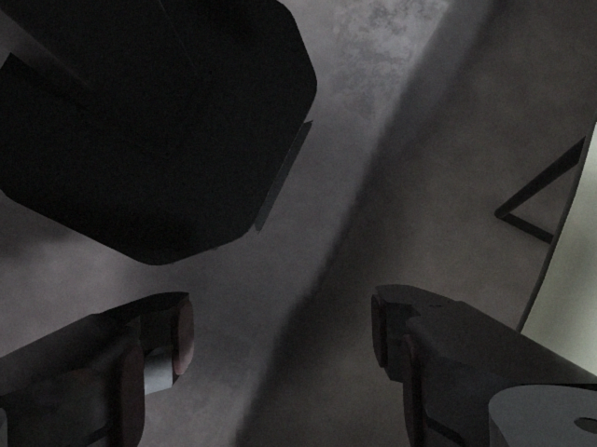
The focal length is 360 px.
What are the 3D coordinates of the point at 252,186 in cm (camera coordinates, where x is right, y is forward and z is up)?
(-7.8, 60.7, 6.2)

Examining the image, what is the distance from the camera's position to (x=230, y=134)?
61.7 centimetres

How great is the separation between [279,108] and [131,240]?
0.34 metres

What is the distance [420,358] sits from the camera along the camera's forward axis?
0.316 feet

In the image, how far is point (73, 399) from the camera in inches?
3.29

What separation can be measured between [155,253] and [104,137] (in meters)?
0.22

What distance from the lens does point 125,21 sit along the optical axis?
1.295ft

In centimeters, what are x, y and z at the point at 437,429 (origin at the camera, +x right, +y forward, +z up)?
(3.4, 8.8, -5.1)

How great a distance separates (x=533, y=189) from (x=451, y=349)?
0.69 meters

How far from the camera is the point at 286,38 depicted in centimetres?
63.7

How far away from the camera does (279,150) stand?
61.4cm

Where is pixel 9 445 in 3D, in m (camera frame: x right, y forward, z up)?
(-0.058, 0.073, -0.045)

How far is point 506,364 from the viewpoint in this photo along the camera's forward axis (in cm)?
7.8

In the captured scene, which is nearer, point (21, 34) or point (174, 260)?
point (21, 34)

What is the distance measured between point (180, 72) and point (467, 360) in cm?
57.5

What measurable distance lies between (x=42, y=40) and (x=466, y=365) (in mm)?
411

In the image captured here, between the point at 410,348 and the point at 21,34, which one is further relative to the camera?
the point at 21,34

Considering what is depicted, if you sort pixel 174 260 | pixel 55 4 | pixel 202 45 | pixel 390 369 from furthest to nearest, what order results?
pixel 202 45 → pixel 174 260 → pixel 55 4 → pixel 390 369

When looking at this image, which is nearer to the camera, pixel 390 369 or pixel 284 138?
pixel 390 369

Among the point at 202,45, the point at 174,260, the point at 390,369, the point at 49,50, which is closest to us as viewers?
the point at 390,369

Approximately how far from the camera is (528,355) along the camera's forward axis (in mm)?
83

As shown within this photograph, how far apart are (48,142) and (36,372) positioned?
66.8cm

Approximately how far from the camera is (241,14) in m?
0.64
